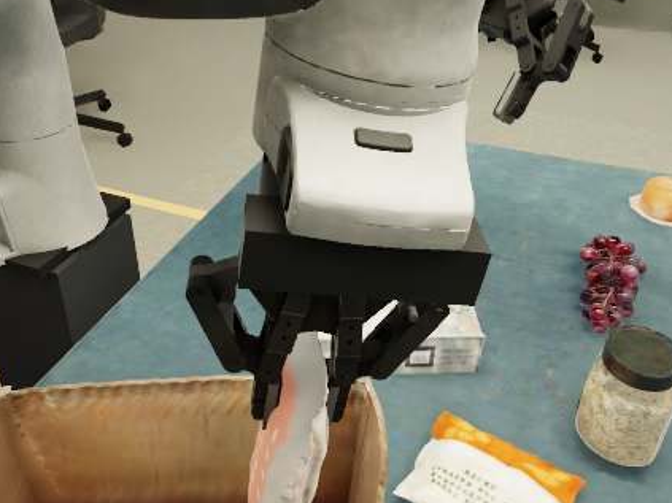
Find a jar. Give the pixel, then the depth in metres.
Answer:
(604, 407), 0.589 metres

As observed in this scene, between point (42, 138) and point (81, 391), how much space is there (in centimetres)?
41.4

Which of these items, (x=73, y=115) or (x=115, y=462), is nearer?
(x=115, y=462)

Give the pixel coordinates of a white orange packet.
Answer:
(467, 486)

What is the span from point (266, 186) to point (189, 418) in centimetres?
24.4

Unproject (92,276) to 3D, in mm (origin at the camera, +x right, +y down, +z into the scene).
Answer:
(-298, 30, 905)

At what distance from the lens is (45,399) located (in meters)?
0.477

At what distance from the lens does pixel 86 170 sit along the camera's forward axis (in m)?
0.872

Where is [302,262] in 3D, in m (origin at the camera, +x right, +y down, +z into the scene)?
(-0.012, 0.004, 0.256)

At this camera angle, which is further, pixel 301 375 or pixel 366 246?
pixel 301 375

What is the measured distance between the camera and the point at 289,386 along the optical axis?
0.396m

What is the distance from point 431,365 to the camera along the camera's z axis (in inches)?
27.71

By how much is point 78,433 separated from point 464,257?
1.122 feet

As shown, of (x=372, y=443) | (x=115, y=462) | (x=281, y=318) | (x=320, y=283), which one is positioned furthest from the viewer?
(x=115, y=462)

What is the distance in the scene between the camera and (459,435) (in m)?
0.614

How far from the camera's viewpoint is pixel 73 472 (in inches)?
20.33

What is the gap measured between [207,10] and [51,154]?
0.638 m

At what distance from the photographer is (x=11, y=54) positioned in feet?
2.375

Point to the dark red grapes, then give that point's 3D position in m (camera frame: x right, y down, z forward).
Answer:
[606, 286], at (0.304, 0.040, 0.796)

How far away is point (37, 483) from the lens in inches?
20.35
